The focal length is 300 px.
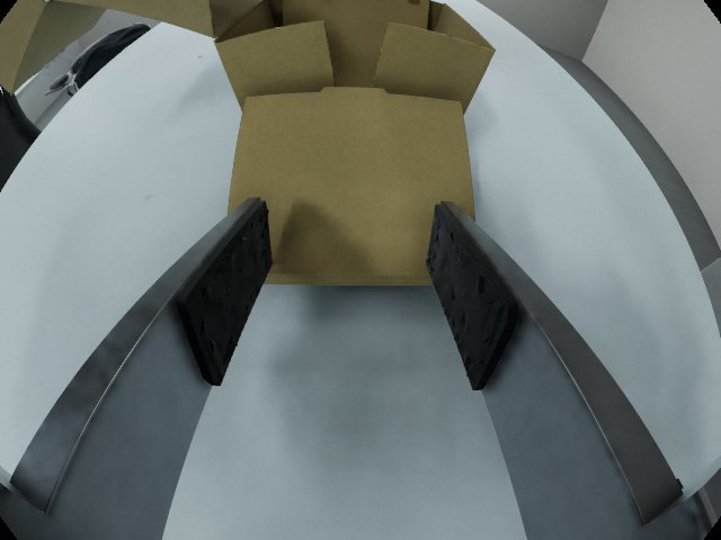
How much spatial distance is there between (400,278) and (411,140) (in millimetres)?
56

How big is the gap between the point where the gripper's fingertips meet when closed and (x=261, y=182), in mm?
44

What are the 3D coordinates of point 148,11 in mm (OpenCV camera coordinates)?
(-91, -111, 71)

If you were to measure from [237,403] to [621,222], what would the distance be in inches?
10.35

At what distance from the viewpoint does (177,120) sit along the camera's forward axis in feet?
0.622

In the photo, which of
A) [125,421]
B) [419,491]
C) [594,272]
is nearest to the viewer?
[125,421]

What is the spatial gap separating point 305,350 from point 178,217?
104 mm

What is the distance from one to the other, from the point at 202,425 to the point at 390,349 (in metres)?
0.084

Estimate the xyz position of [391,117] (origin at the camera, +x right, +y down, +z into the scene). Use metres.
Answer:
(0.013, -0.063, 0.112)

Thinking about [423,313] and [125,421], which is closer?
[125,421]

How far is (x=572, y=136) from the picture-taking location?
20.6 centimetres

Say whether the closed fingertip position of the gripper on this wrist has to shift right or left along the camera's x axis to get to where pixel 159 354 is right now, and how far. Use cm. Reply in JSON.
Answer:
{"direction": "left", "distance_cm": 2.6}

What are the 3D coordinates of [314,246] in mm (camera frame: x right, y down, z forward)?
(-16, -8, 107)

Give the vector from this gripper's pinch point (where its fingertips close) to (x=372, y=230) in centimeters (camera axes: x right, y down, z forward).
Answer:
(0.8, -0.3, 1.6)

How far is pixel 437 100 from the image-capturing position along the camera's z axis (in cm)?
11.4

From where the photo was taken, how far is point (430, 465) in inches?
3.78

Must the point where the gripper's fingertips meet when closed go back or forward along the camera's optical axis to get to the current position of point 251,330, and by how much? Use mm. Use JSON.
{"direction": "forward", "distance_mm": 26}

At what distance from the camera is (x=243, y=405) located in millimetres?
104

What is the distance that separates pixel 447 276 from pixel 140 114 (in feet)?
0.975

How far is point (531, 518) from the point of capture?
2.9 centimetres

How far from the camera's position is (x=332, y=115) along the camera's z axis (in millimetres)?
111

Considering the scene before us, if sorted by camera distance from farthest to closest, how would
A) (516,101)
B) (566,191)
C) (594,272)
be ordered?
(516,101) > (566,191) > (594,272)

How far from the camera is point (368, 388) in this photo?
0.110m

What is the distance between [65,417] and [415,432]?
10.9 cm

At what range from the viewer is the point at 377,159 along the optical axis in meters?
0.110

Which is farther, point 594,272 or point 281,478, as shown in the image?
point 594,272

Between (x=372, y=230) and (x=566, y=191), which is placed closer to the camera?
(x=372, y=230)
